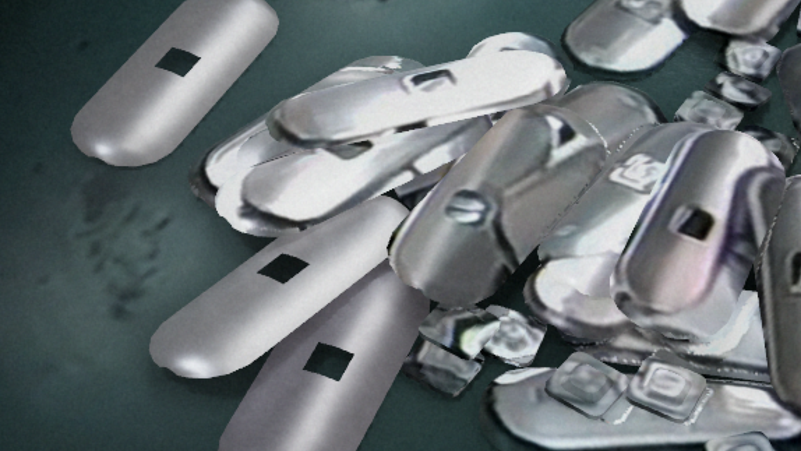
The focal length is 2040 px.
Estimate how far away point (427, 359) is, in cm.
32.3
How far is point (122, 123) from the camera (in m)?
0.358
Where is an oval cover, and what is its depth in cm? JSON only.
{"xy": [549, 176], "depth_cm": 34.7}
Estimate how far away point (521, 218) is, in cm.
33.9
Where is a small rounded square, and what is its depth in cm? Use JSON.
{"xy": [574, 377], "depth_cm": 31.7}
